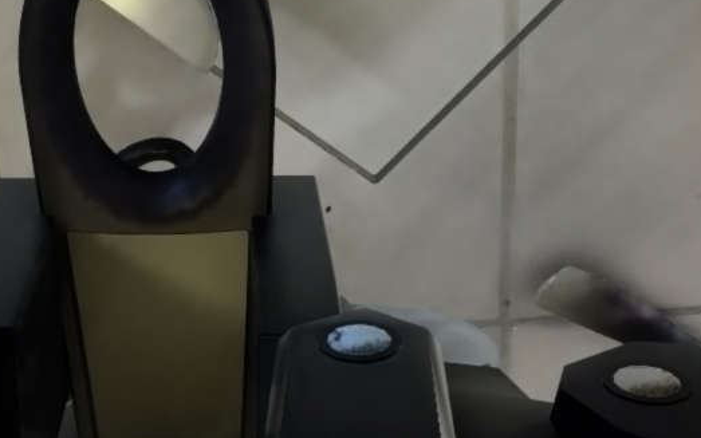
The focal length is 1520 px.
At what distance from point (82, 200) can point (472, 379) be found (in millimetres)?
42

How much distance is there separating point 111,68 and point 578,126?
0.325 feet

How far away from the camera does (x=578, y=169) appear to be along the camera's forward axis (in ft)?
1.088

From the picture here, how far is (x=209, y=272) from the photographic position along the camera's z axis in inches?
5.53

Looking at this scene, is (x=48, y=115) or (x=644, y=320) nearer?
(x=48, y=115)

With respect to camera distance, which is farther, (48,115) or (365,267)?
(365,267)

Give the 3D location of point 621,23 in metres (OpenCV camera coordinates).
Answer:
(0.055, -0.040, 0.310)

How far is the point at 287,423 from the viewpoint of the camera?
0.094 meters

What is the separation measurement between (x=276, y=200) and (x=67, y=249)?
0.020 meters

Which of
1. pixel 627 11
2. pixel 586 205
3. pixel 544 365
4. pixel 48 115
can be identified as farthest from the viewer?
pixel 544 365

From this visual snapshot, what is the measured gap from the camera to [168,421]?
14.9 centimetres

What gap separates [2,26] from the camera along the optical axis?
30.1cm

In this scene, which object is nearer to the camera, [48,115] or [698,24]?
[48,115]

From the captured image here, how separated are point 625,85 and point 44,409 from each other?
211mm

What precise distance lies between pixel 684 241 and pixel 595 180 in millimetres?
28

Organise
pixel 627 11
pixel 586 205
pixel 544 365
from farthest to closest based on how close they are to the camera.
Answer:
1. pixel 544 365
2. pixel 586 205
3. pixel 627 11

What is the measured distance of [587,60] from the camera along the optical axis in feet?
1.034

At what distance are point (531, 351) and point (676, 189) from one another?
0.054m

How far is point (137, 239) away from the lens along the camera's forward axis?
0.454 feet

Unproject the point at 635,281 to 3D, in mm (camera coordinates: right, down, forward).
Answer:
(65, 14, 352)

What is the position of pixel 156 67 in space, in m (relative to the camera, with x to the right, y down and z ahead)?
(-0.040, -0.031, 0.309)

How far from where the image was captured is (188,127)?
319 mm

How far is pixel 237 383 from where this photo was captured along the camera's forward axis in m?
0.147
